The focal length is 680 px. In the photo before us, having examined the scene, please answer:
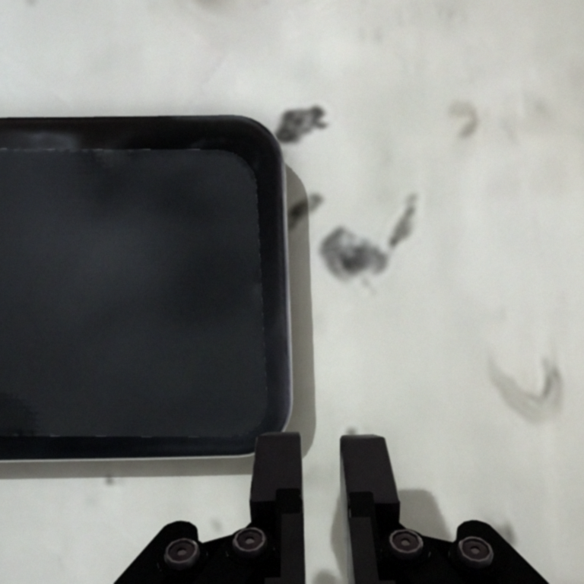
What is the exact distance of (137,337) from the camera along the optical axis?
0.512 feet

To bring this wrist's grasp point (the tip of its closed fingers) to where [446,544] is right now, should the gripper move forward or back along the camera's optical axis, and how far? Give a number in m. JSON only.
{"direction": "back", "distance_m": 0.029}

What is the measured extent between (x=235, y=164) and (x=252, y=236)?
0.018 meters

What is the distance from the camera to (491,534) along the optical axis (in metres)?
0.101

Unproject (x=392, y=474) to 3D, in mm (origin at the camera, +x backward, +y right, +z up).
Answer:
(-114, 17, -31)

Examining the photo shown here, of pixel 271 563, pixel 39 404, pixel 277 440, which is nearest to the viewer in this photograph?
pixel 271 563

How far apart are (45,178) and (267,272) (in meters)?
0.057

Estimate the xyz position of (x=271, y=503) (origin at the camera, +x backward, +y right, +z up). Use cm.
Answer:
(-10.8, -0.3, -3.4)

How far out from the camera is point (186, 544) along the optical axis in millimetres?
98

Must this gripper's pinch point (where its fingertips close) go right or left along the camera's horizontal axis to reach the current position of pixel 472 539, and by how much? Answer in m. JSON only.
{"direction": "right", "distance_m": 0.021}

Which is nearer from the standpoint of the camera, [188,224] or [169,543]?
[169,543]

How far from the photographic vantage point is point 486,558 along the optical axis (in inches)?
3.74

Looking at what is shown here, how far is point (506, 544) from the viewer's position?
0.326 ft

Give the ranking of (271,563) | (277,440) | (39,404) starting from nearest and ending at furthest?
(271,563) → (277,440) → (39,404)

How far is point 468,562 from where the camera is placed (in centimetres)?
9.5

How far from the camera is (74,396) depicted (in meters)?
0.155

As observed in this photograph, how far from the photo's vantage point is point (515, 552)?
98 mm

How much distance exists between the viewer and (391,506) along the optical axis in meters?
0.108

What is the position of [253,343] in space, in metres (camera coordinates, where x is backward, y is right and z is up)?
(-0.156, -0.009, -0.012)

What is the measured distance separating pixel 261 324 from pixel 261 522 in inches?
2.24

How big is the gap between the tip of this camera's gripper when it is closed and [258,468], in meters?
0.022

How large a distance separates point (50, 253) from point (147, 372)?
3.6cm

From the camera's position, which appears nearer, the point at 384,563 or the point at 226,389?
the point at 384,563

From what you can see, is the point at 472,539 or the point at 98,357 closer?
the point at 472,539

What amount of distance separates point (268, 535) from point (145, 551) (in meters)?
0.018

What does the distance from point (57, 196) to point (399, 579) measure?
0.114 m

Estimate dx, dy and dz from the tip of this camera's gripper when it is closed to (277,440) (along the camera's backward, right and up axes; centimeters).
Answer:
(1.2, -0.8, 0.5)
